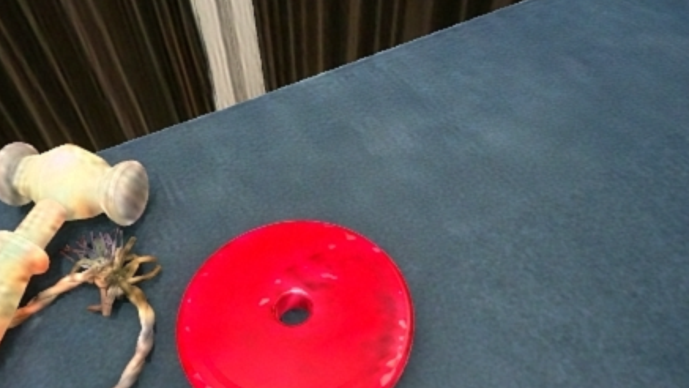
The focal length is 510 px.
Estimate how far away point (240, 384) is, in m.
0.187
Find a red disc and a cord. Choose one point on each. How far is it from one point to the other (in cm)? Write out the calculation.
Red disc: at (363, 308), depth: about 20.3 cm
Cord: at (104, 267), depth: about 23.2 cm
Offset across the image: about 11.5 cm
Depth offset = 23.2 - 20.3 = 2.9 cm
Distance = sqrt(offset across the image^2 + depth offset^2) = sqrt(11.5^2 + 2.9^2) = 11.9 cm
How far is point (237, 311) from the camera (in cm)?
20.6
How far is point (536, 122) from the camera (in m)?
0.286
